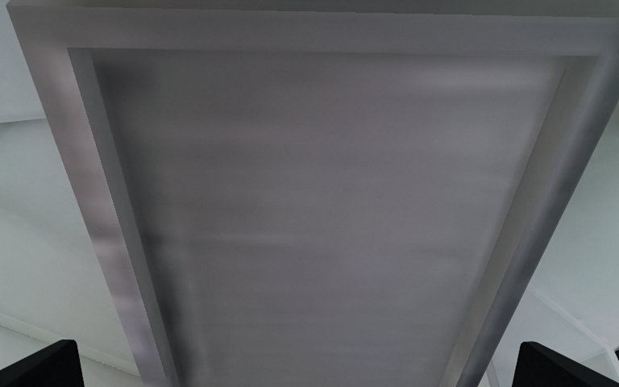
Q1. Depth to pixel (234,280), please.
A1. 55 millimetres

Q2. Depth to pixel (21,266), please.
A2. 407 millimetres

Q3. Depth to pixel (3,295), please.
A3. 386 millimetres

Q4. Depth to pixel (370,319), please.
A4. 61 millimetres

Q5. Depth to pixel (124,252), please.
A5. 47 millimetres

